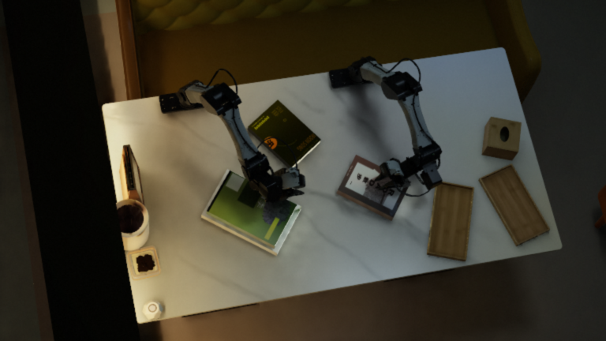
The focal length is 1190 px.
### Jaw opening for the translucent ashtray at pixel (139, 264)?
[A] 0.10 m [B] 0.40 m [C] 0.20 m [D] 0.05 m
[A] 0.10 m

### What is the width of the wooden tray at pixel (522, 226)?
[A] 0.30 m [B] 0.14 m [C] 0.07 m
[B] 0.14 m

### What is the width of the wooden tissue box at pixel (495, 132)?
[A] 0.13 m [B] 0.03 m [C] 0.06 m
[A] 0.13 m

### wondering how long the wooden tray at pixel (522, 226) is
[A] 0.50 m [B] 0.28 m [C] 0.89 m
[B] 0.28 m

